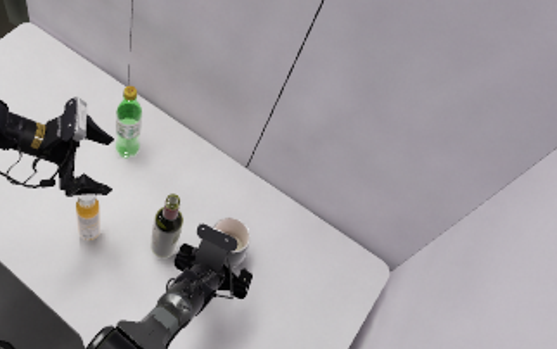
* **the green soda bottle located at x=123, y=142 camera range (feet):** 4.0
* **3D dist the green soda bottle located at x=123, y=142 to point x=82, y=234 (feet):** 0.8
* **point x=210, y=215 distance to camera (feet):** 4.2
